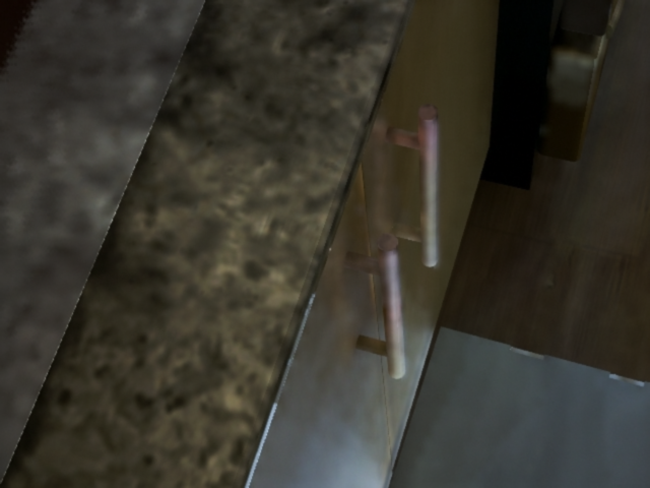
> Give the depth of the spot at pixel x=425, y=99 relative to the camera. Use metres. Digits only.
0.931
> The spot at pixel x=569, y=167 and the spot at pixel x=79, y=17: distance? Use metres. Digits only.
1.128
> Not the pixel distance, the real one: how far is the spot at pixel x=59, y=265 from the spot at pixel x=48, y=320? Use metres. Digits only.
0.023
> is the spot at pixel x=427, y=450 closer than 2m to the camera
yes
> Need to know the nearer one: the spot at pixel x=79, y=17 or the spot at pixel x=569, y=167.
spot at pixel x=79, y=17
